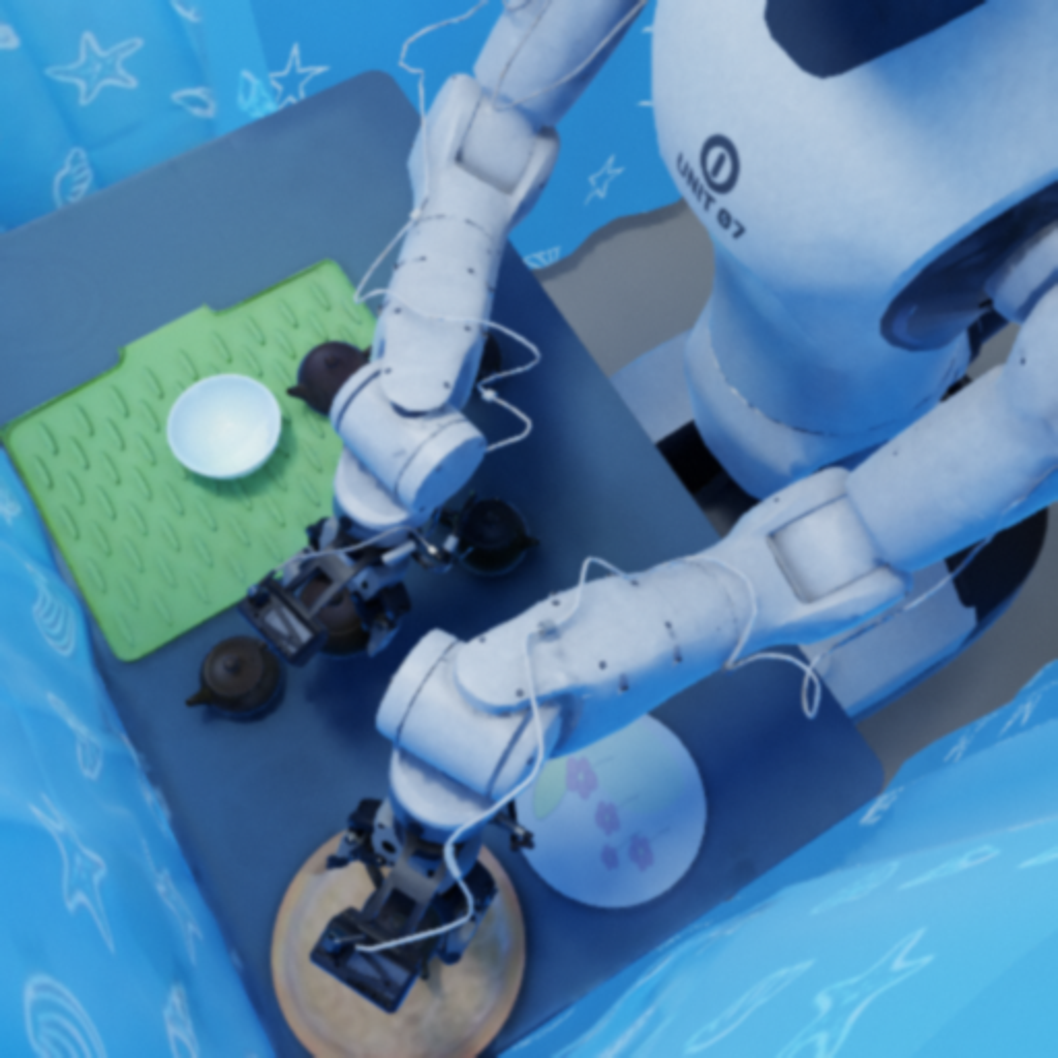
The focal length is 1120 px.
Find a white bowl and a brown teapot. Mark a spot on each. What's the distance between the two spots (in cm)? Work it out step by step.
White bowl: at (230, 443), depth ~ 115.6 cm
Brown teapot: at (201, 697), depth ~ 102.6 cm
Offset in the image plane ~ 24.4 cm
Depth offset = 115.6 - 102.6 = 13.0 cm
Total distance = sqrt(offset in the image plane**2 + depth offset**2) = sqrt(24.4**2 + 13.0**2) = 27.6 cm
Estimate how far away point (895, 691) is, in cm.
154.0
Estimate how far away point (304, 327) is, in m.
1.219
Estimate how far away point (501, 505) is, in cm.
109.0
